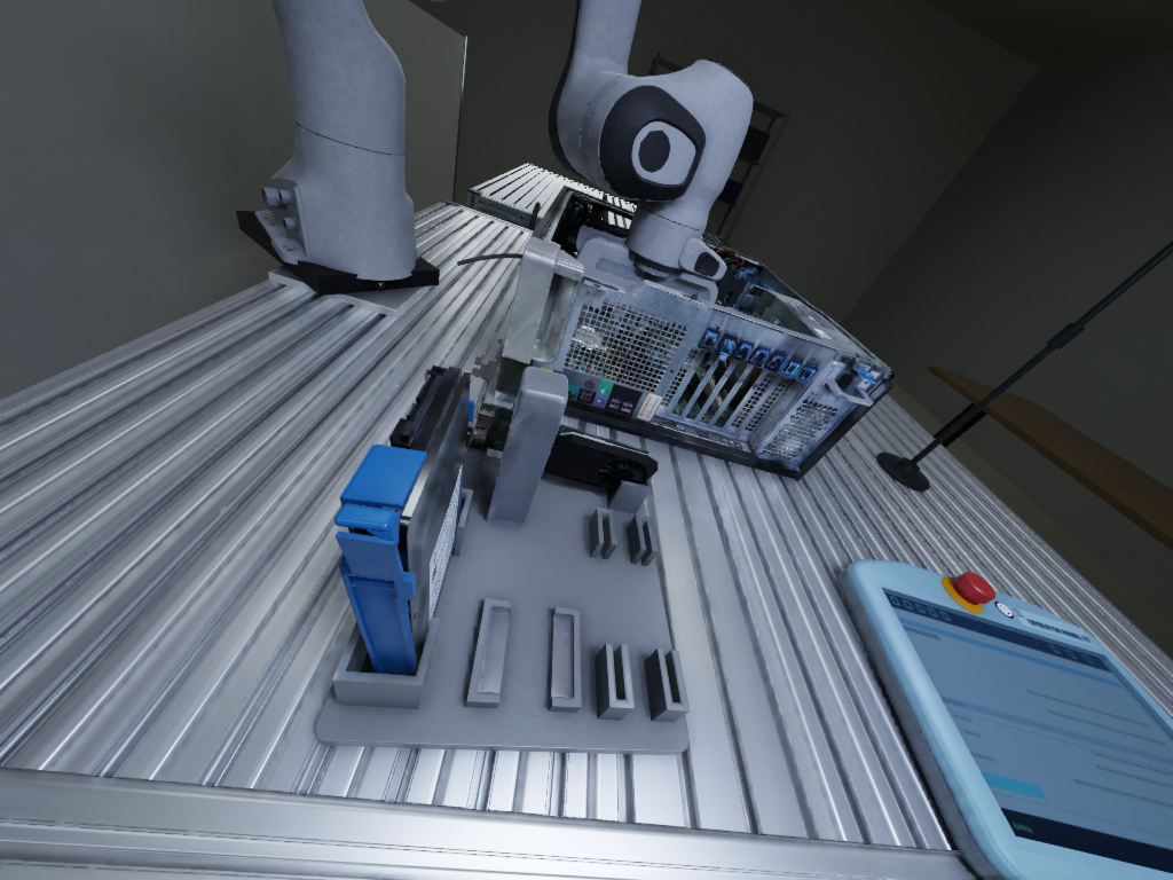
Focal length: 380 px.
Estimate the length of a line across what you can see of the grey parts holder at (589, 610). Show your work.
Physical size ≈ 18.3 cm
Edge pixels: (501, 750), (511, 420)
Apparent size = √((511 - 501)² + (750 - 420)²) = 330 px
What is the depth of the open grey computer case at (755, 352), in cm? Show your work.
Physical size ≈ 42.6 cm
Edge pixels: (515, 288), (889, 389)
Apparent size = √((889 - 515)² + (389 - 288)²) = 387 px
Depth = focal length · physical size / apparent size = 380 · 42.6 / 387 = 41.8 cm
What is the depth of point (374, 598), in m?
0.144
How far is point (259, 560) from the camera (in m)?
0.243
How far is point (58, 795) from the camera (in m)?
0.156
